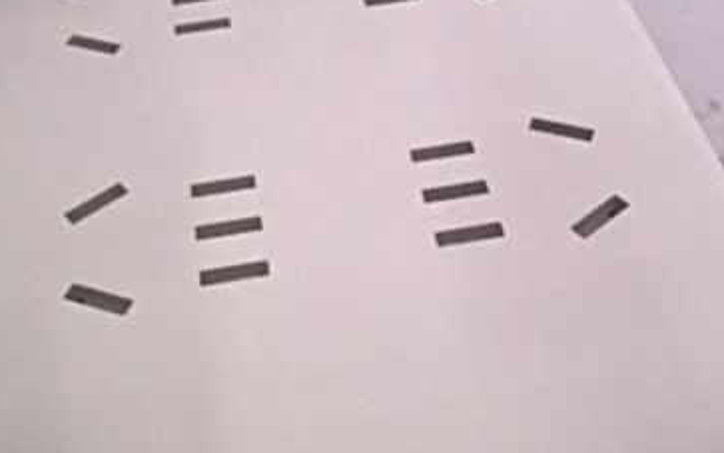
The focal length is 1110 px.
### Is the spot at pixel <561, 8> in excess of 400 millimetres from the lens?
no

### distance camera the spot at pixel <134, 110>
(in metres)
about 0.133 metres

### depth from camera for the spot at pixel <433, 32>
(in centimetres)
about 14.1 centimetres

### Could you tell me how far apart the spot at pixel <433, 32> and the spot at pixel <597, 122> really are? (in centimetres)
about 2.5 centimetres

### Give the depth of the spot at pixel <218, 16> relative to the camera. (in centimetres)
about 14.5 centimetres

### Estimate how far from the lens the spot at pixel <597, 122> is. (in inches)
about 5.1 inches

